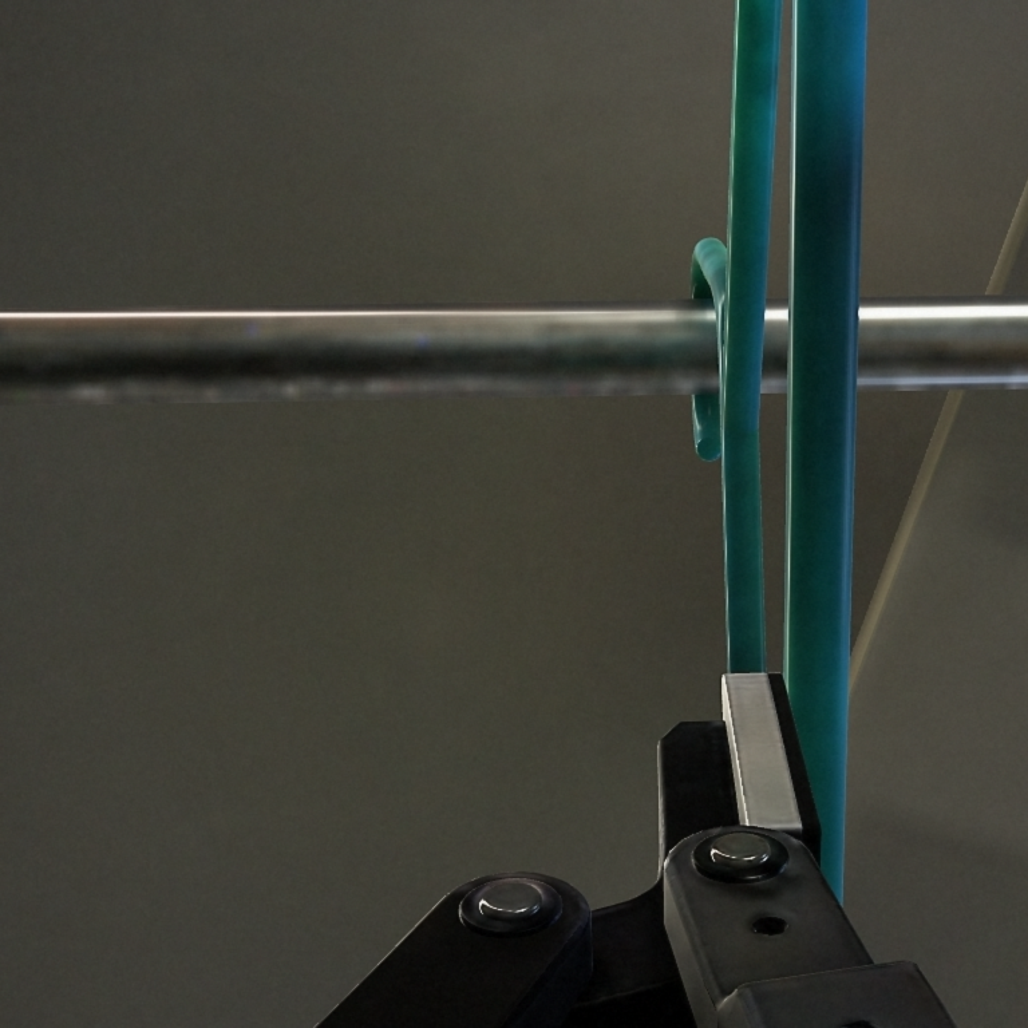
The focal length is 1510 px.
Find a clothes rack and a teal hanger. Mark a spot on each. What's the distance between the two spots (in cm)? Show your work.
Clothes rack: at (123, 344), depth ≈ 38.4 cm
Teal hanger: at (822, 261), depth ≈ 18.6 cm
Difference across the image ≈ 16.0 cm
Depth difference = 38.4 - 18.6 = 19.8 cm
Straight-line distance = √(difference across the image² + depth difference²) = √(16.0² + 19.8²) = 25.5 cm
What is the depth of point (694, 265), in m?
0.402
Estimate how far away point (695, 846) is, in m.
0.121
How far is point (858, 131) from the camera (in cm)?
18.3
